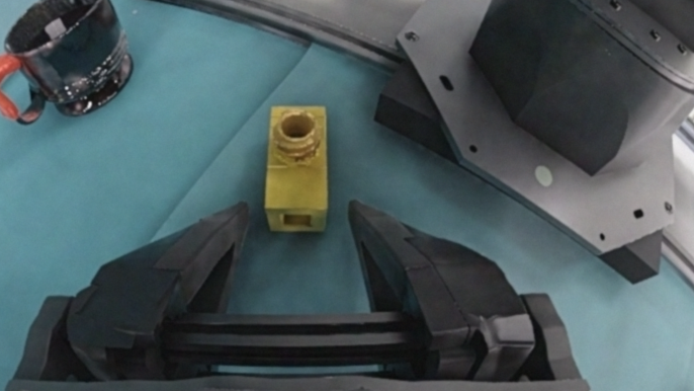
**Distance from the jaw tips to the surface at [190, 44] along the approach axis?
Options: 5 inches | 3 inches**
5 inches

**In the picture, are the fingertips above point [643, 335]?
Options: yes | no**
yes

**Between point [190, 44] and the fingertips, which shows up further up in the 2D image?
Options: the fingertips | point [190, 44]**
point [190, 44]

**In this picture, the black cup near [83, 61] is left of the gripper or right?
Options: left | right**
left

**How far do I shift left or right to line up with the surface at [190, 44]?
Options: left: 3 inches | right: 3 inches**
left: 3 inches

